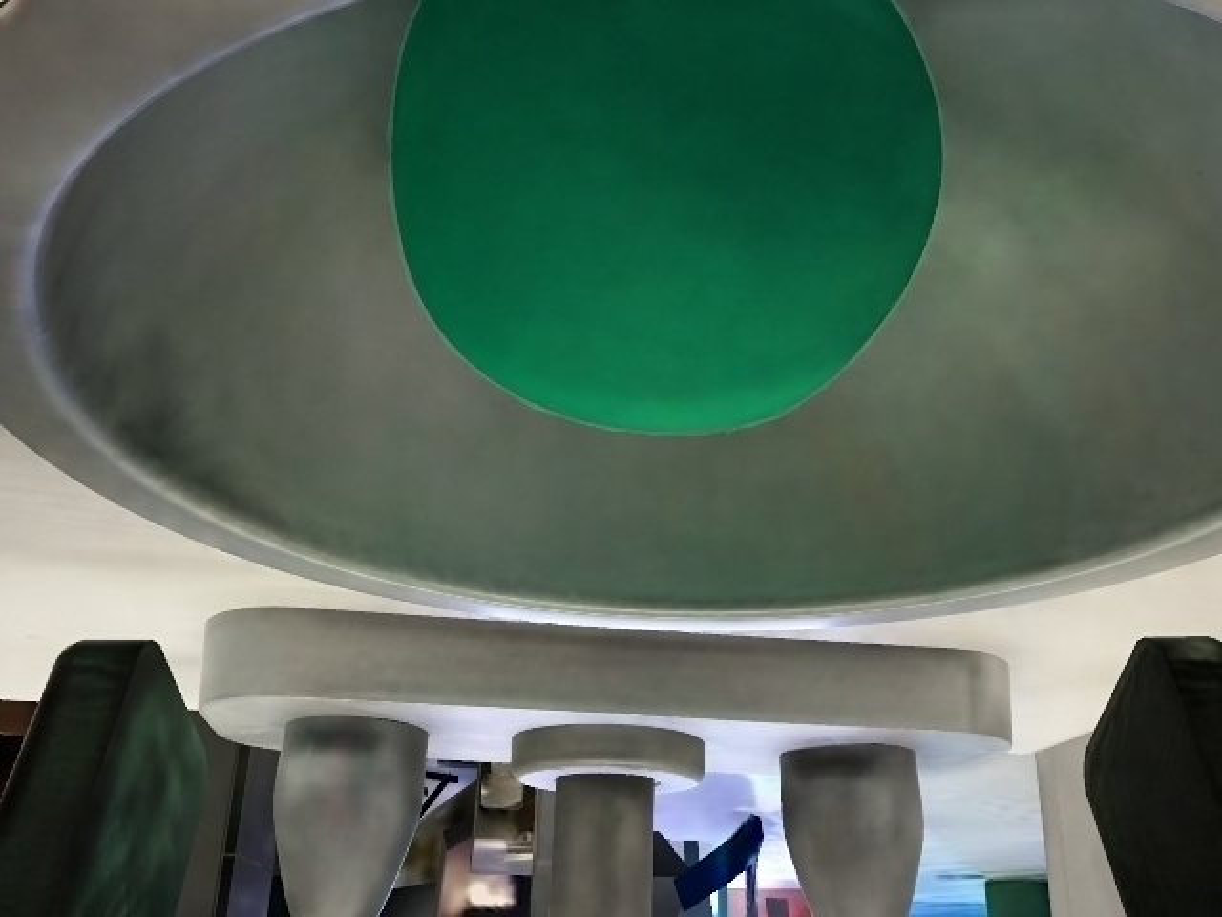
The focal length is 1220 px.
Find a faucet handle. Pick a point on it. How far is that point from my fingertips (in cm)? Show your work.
Where the fingertips would meet: at (635, 598), depth ≈ 11.6 cm
Faucet handle: at (358, 795), depth ≈ 22.1 cm
Forward = object depth - fingertip depth = 22.1 - 11.6 = 10.5 cm
Right of the fingertips ≈ -4.8 cm
Down from the fingertips ≈ 4.8 cm
Distance = √(forward² + right² + down²) = √(10.5² + (-4.8)² + 4.8²) = 12.5 cm
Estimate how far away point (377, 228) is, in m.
0.18
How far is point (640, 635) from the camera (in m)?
0.23
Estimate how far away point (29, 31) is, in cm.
8.2
